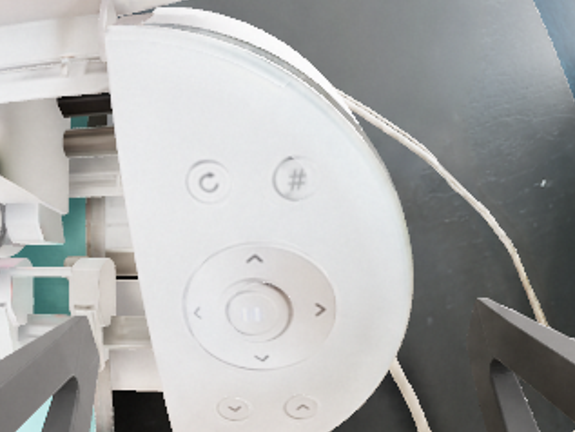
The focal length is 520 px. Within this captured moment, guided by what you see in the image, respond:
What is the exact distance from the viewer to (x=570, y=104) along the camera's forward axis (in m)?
0.227

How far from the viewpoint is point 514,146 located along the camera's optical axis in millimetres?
224

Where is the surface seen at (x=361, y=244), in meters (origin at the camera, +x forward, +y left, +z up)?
(0.124, -0.018, -0.007)

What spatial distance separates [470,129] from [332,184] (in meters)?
0.134

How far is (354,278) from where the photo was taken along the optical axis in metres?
0.128

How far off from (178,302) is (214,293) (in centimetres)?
1.0

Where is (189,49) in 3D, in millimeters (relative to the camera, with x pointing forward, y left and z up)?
(103, 20, 34)

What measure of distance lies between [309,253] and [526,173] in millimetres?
147

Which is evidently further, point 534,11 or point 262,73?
point 534,11

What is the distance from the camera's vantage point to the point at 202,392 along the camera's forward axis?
5.64 inches

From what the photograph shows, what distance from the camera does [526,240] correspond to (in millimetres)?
220

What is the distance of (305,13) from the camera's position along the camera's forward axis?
0.228 meters

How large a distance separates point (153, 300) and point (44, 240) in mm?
53

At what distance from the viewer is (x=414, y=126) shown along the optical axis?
224mm

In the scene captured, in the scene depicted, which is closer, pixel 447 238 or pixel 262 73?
pixel 262 73

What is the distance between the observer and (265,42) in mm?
115

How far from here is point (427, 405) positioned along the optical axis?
21.2cm

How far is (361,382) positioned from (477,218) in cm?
11.0

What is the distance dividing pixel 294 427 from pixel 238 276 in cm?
5.7

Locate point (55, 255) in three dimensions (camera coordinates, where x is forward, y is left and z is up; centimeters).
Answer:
(18.0, 8.6, -1.5)
